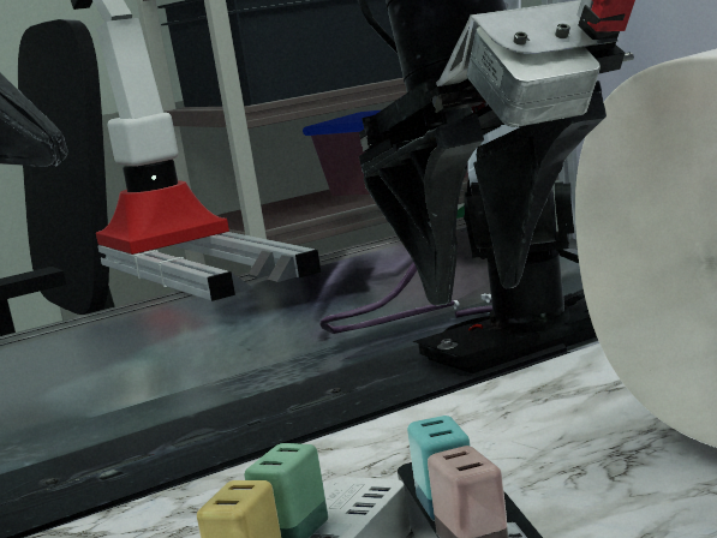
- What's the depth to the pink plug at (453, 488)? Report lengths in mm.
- 552 millimetres
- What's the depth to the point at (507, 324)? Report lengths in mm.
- 993 millimetres
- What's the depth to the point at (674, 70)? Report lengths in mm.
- 655 millimetres
